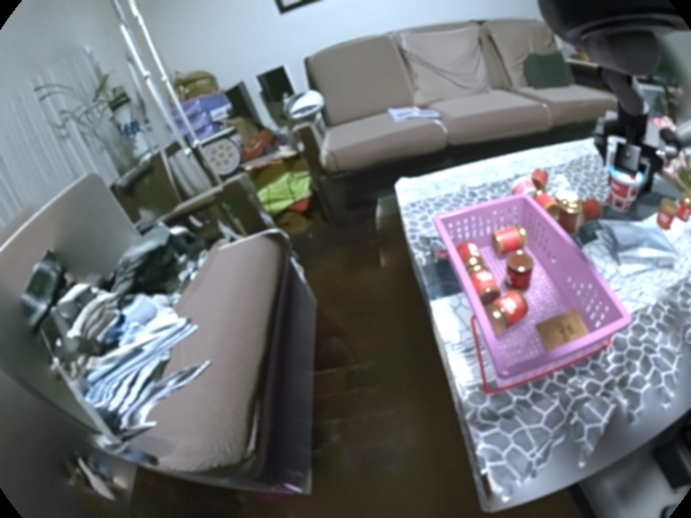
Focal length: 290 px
Check whether the distance from the camera to the pink plastic basket seen at (x=515, y=375) is below 0.1 metres. Answer yes or no. -> No
Find the distance between the silver foil pouch seen at (x=652, y=237) and the camera. Use m. -> Approximately 0.336 metres
Kindly provide the distance between the red jar seen at (x=466, y=254) and the pink plastic basket seen at (x=515, y=375). Use m. -> Approximately 0.262 metres
Distance of pixel (x=558, y=230) from the lens? Use m. -> Approximately 0.381 metres
For this image, determine the depth of the red jar seen at (x=466, y=254). Use m. -> Approximately 0.483 metres
